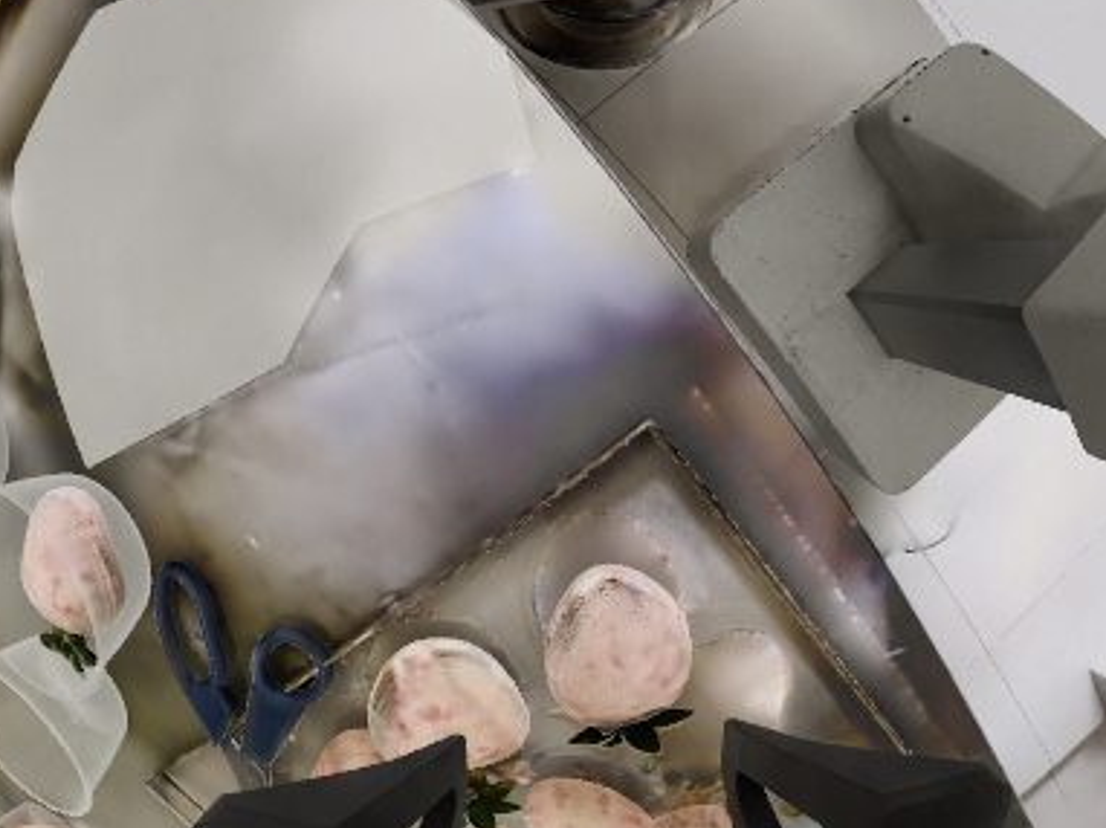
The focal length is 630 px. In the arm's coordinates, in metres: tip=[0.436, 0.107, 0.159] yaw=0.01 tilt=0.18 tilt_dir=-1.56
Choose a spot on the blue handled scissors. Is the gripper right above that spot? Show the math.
Blue handled scissors: at (279, 722)
Going straight down, the gripper lands at: (591, 624)
Offset right in the image ≈ -0.134 m
Offset up in the image ≈ -0.077 m
Image right, in the arm's axes = (cos(yaw), sin(yaw)) = (cos(0.01), sin(0.01)) = (1.000, 0.010)
Image up, in the arm's axes = (-sin(yaw), cos(yaw)) = (-0.010, 1.000)
Move = offset right × image right + offset up × image up = -0.134 × (1.000, 0.010) + (-0.077) × (-0.010, 1.000) = (-0.133, -0.078) m
New position = tip + move = (0.436, 0.107) + (-0.133, -0.078) = (0.303, 0.029) m
Distance to move = √((-0.133)² + (-0.078)²) = 0.154 m
Lined up (within 0.02 m)? 0.154 ≥ 0.02, so no
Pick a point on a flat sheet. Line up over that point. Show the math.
Flat sheet: at (302, 99)
Going straight down, the gripper lands at: (591, 624)
Offset right in the image ≈ -0.103 m
Offset up in the image ≈ 0.173 m
Image right, in the arm's axes = (cos(yaw), sin(yaw)) = (cos(0.01), sin(0.01)) = (1.000, 0.010)
Image up, in the arm's axes = (-sin(yaw), cos(yaw)) = (-0.010, 1.000)
Move = offset right × image right + offset up × image up = -0.103 × (1.000, 0.010) + 0.173 × (-0.010, 1.000) = (-0.105, 0.172) m
New position = tip + move = (0.436, 0.107) + (-0.105, 0.172) = (0.331, 0.279) m
Distance to move = √((-0.105)² + 0.172²) = 0.202 m
Lined up before moving (within 0.02 m)? 0.202 ≥ 0.02, so no
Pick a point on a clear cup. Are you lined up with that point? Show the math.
Clear cup: at (73, 522)
Going straight down, the gripper lands at: (591, 624)
Offset right in the image ≈ -0.204 m
Offset up in the image ≈ 0.020 m
Image right, in the arm's axes = (cos(yaw), sin(yaw)) = (cos(0.01), sin(0.01)) = (1.000, 0.010)
Image up, in the arm's axes = (-sin(yaw), cos(yaw)) = (-0.010, 1.000)
Move = offset right × image right + offset up × image up = -0.204 × (1.000, 0.010) + 0.020 × (-0.010, 1.000) = (-0.204, 0.018) m
New position = tip + move = (0.436, 0.107) + (-0.204, 0.018) = (0.232, 0.125) m
Distance to move = √((-0.204)² + 0.018²) = 0.205 m
Lined up (within 0.02 m)? 0.205 ≥ 0.02, so no
